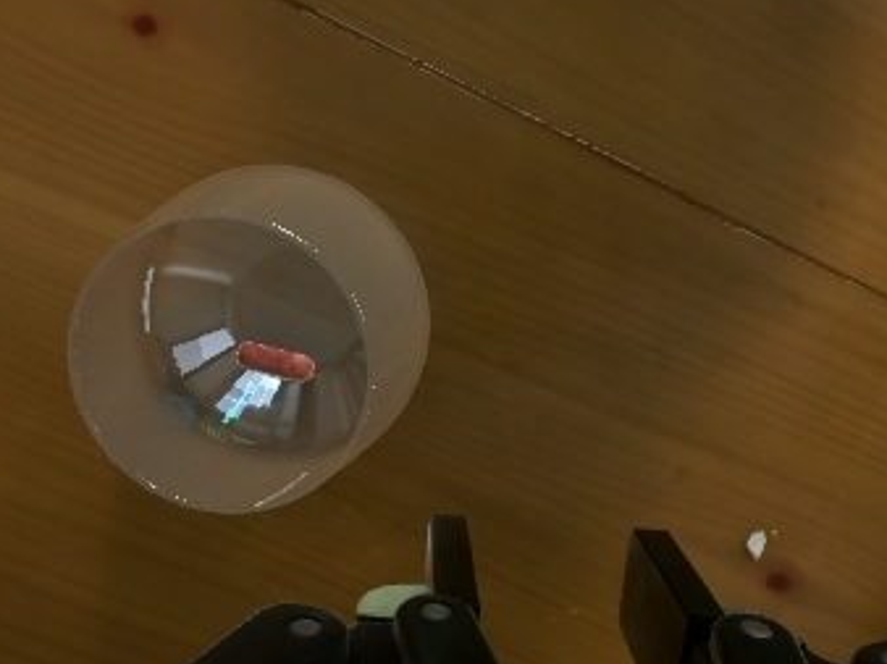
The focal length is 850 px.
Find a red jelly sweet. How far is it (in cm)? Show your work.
Position in the image: (255, 355)
Edges: (236, 353), (311, 371)
Size in pixels = sqrt((311 - 236)^2 + (371 - 353)^2) = 77 px
True size ≈ 2.5 cm
Depth = focal length * true size / size in pixels = 850 * 2.5 / 77 = 27.6 cm
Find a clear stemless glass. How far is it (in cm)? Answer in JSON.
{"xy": [135, 355], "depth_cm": 25.3}
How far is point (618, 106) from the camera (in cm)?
27.4
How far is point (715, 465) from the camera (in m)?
0.309
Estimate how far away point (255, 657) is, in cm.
10.6
